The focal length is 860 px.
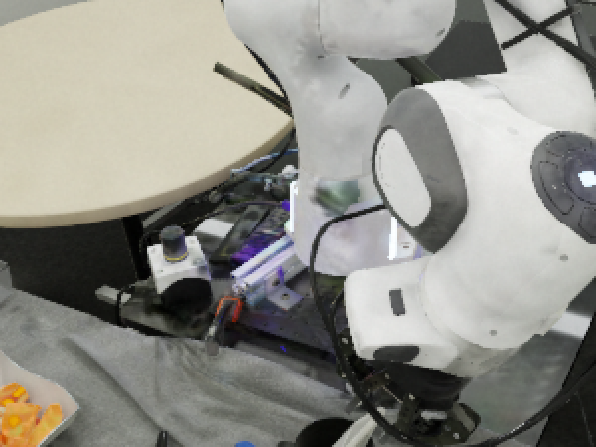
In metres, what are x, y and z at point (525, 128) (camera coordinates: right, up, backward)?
(0.137, 0.056, -0.544)

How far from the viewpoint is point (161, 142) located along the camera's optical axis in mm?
1597

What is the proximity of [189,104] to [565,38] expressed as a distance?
1150mm

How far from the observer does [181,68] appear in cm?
182.6

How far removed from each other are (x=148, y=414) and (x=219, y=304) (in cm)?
19.7

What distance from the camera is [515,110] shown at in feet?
1.916

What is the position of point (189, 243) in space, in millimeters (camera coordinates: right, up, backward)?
(-157, -29, -1235)

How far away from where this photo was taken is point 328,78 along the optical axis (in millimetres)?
1012

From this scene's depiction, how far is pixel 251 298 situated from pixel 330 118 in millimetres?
296

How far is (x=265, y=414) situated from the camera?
3.410ft

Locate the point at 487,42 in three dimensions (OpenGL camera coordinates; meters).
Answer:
(0.362, 0.343, -1.738)

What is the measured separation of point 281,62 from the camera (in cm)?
98.5

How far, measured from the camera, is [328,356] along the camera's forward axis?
3.633 feet

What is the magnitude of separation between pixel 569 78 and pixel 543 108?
0.131ft

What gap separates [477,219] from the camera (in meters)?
0.544

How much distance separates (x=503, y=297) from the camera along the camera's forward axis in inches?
21.45
